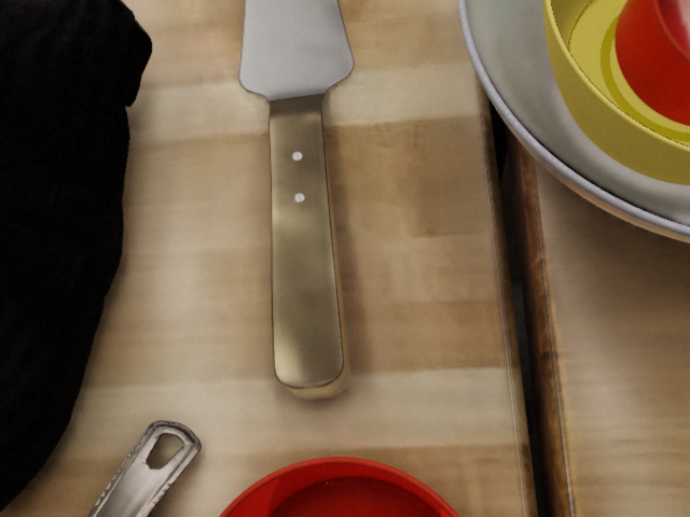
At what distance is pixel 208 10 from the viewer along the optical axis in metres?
0.32

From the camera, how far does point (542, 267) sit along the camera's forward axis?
0.26m

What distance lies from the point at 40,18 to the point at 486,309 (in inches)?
7.70

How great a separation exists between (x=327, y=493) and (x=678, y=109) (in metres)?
0.17

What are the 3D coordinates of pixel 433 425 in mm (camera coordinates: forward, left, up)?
(249, -31, -59)

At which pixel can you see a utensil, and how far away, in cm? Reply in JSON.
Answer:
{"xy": [306, 277], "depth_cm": 25.0}

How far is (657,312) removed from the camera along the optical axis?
0.830 feet

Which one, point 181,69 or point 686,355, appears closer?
point 686,355

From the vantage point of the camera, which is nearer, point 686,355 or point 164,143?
point 686,355

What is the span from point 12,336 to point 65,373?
0.03 metres

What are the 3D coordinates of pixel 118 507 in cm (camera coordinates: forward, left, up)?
(23.4, 7.5, -8.3)

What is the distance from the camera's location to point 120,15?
26.4 centimetres

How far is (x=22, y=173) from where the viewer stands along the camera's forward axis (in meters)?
0.25

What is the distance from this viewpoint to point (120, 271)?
283 millimetres

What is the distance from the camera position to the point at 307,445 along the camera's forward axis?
0.824 ft

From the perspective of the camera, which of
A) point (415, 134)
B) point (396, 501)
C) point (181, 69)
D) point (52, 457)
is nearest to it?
point (396, 501)

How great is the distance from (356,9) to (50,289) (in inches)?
7.06

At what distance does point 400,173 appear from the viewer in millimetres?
284
